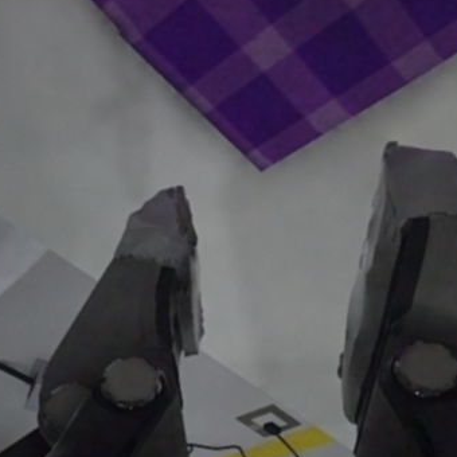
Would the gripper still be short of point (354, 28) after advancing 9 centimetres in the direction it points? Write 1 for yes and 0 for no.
1
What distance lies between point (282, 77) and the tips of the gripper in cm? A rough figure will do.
14 centimetres
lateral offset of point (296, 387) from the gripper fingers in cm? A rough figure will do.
Right by 3 centimetres
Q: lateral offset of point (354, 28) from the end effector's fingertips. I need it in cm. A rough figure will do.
Right by 3 centimetres
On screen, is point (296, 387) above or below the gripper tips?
Below
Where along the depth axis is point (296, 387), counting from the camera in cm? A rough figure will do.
47 centimetres
